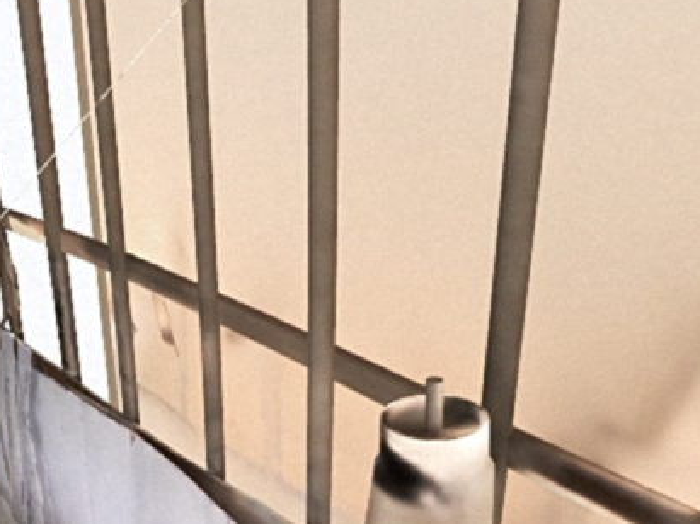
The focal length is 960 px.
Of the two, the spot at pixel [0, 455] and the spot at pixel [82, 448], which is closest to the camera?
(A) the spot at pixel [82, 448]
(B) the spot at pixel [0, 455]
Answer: (A)
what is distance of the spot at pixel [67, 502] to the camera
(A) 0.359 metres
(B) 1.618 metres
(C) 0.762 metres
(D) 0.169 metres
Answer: (C)
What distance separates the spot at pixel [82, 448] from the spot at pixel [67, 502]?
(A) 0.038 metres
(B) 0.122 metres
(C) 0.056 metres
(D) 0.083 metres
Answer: (D)
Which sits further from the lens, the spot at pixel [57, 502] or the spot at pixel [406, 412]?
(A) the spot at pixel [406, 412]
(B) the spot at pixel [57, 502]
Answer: (B)
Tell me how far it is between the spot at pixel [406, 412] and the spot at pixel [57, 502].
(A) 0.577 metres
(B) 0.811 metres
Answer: (A)
